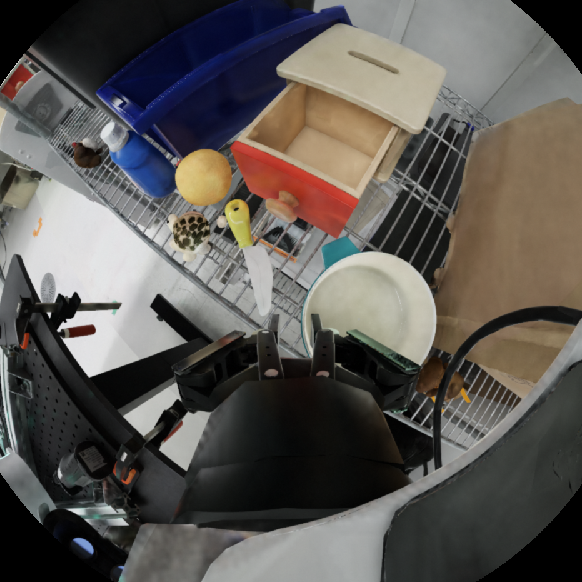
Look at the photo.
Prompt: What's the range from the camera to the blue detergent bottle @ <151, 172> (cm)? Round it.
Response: The blue detergent bottle @ <151, 172> appears at a camera distance of 21 centimeters.

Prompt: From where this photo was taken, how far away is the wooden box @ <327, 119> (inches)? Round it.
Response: In camera coordinates, the wooden box @ <327, 119> has a depth of 9 inches.

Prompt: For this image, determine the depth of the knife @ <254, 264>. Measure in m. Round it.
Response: The knife @ <254, 264> sits 0.26 meters from the camera.

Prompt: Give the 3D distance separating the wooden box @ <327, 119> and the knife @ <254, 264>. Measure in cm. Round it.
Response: Straight-line distance, the wooden box @ <327, 119> to the knife @ <254, 264>: 19 centimeters.

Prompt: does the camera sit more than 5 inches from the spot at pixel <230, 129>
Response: Yes.

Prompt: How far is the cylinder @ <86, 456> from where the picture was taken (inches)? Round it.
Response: In this image, the depth of the cylinder @ <86, 456> is roughly 7 inches.

